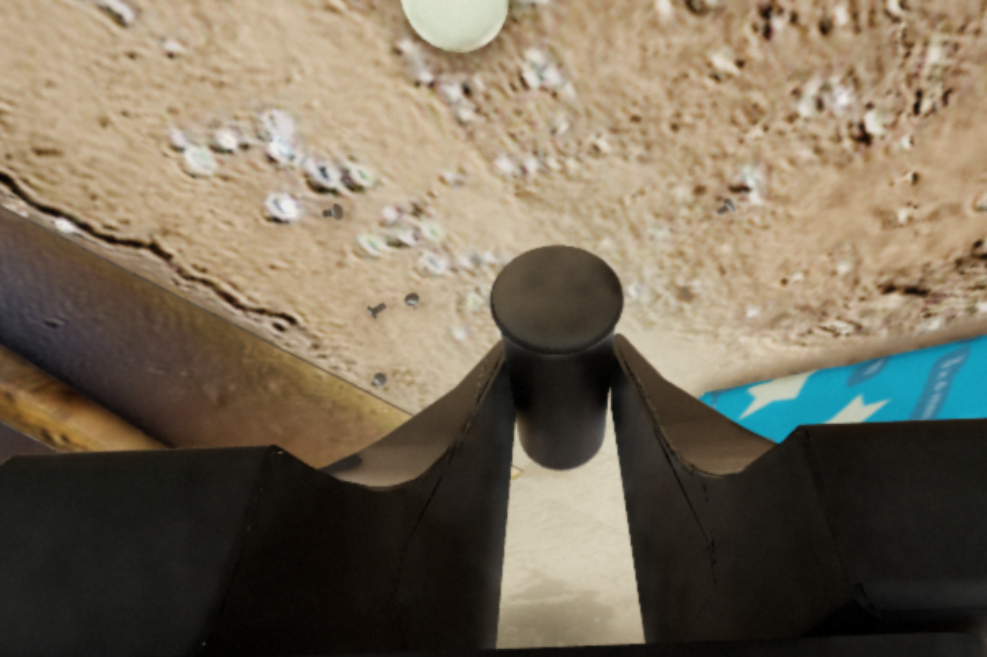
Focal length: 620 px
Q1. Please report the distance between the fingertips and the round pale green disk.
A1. Around 4.8 inches to the round pale green disk.

